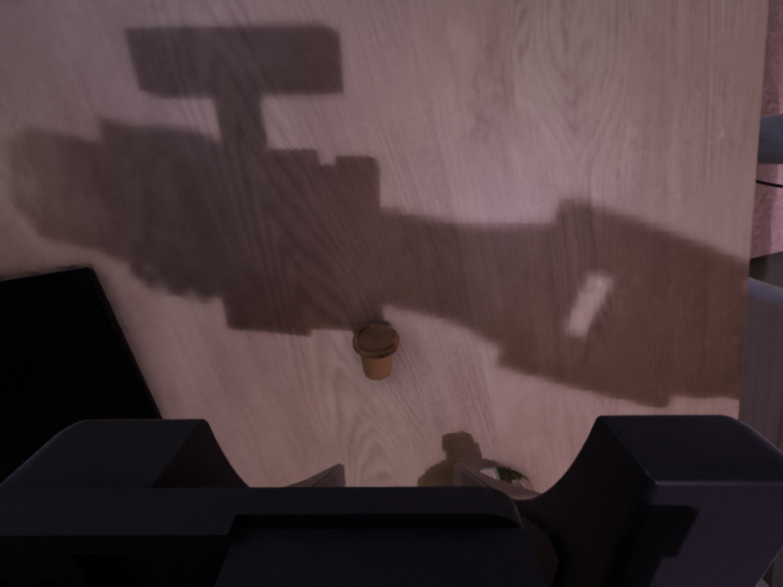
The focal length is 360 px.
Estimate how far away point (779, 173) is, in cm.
87.4
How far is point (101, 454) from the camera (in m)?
0.044
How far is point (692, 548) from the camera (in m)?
0.045
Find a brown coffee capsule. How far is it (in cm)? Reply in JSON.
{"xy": [377, 339], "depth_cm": 23.2}
